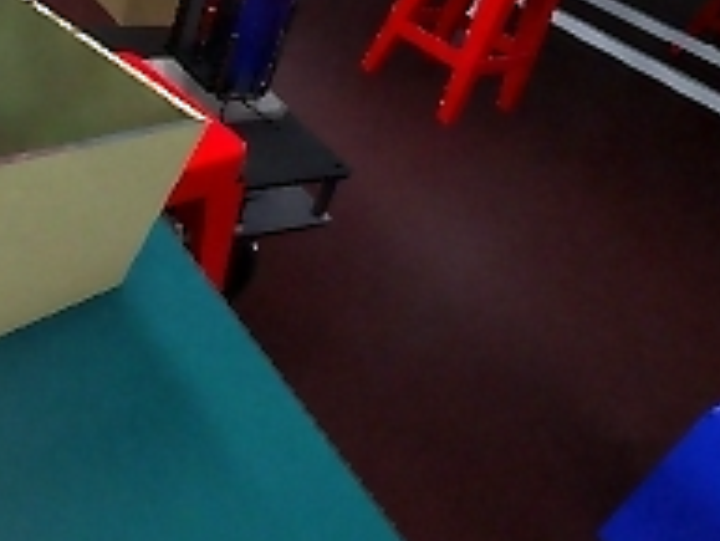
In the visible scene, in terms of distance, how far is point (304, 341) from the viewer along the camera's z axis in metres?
1.46

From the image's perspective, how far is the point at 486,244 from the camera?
1.95 metres

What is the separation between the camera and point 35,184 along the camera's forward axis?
195mm

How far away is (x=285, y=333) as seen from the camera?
1456 mm

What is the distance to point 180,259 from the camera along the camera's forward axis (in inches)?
12.10

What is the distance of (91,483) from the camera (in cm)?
22.2

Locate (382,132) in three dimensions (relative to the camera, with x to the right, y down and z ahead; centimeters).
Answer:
(3.6, -38.4, 220.6)

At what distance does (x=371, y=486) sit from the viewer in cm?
129.2

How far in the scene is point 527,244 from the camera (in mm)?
2021

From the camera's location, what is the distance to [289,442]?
26.5 centimetres
